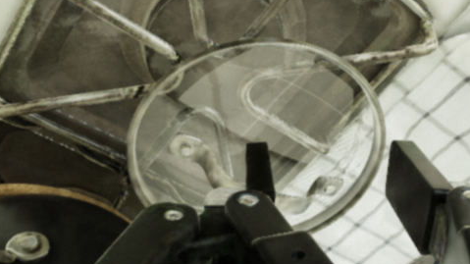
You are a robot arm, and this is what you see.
| the grate at 160,46 approach depth from the fingertips (centimeters) | 13 |
| sideways move to the grate at 160,46 (centimeters) | left: 7 |
